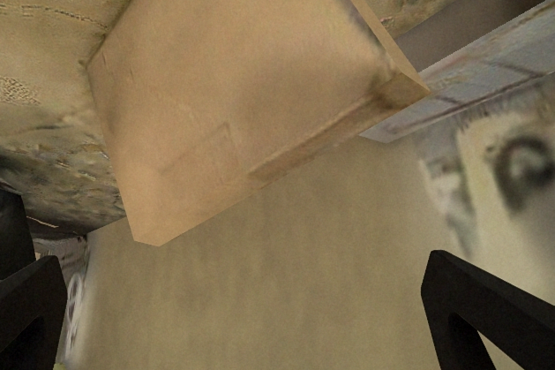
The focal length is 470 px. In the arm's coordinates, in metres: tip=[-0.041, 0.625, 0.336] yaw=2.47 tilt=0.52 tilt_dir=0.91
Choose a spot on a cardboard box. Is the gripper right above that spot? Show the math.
Cardboard box: at (258, 43)
Where the gripper would land: above the picture
Offset right in the picture: about 0.014 m
Offset up in the picture: about -0.081 m
Picture right, in the arm's axes = (cos(yaw), sin(yaw)) = (cos(2.47), sin(2.47)) = (-0.783, 0.622)
Picture up, in the arm's axes = (-sin(yaw), cos(yaw)) = (-0.622, -0.783)
Move = offset right * picture right + offset up * picture up = 0.014 * (-0.783, 0.622) + (-0.081) * (-0.622, -0.783) = (0.039, 0.072) m
Goal = tip + move = (-0.041, 0.625) + (0.039, 0.072) = (-0.002, 0.697) m
Length of the move = sqrt(0.039^2 + 0.072^2) = 0.082 m
Lined up (within 0.02 m)? 0.082 >= 0.02, so no
